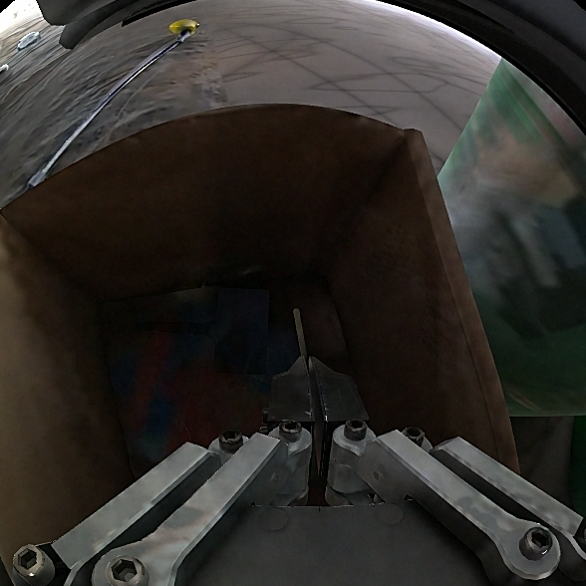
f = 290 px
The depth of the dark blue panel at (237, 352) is 205 mm.
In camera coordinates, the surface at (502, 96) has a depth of 100 mm.
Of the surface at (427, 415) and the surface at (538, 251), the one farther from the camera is the surface at (427, 415).
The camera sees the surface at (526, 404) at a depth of 152 mm.
